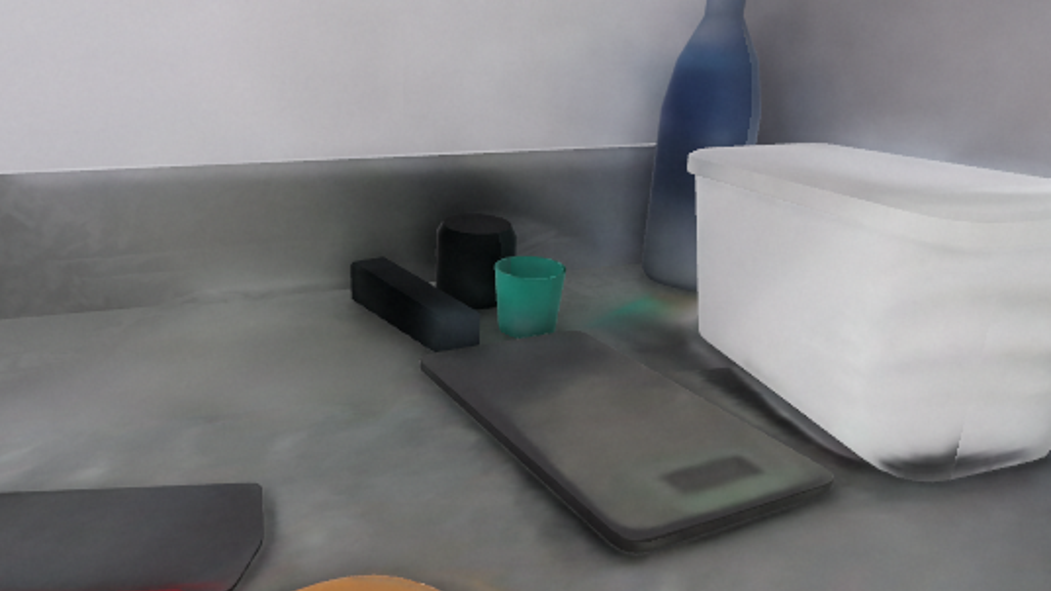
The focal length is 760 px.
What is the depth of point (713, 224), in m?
0.539
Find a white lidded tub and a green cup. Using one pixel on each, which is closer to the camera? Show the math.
White lidded tub: pixel (891, 337), depth ≈ 39.2 cm
Green cup: pixel (541, 288), depth ≈ 55.4 cm
Comparison: 39.2 < 55.4
Answer: white lidded tub
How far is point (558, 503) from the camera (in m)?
0.385
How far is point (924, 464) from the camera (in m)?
0.401
